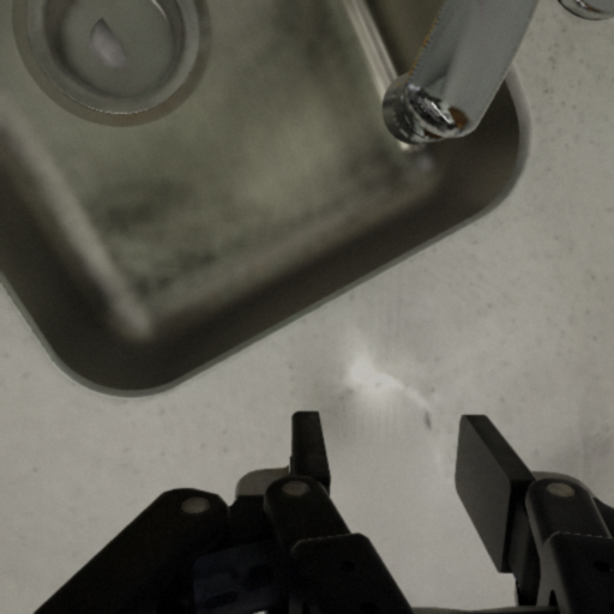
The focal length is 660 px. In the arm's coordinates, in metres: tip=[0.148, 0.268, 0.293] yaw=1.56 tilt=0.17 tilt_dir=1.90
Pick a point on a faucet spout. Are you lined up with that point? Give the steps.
Faucet spout: at (441, 88)
Spot straight below the gripper: (246, 273)
Gap right in the picture ≈ 0.017 m
Gap up in the picture ≈ 0.093 m
Picture right, in the arm's axes = (cos(yaw), sin(yaw)) = (cos(1.56), sin(1.56)) = (0.011, 1.000)
Picture up, in the arm's axes = (-sin(yaw), cos(yaw)) = (-1.000, 0.011)
Move = gap right * picture right + gap up * picture up = 0.017 * (0.011, 1.000) + 0.093 * (-1.000, 0.011) = (-0.093, 0.018) m
Target = tip + move = (0.148, 0.268) + (-0.093, 0.018) = (0.055, 0.286) m
Length of the move = sqrt((-0.093)^2 + 0.018^2) = 0.095 m
Lined up (within 0.02 m)? 0.095 >= 0.02, so no
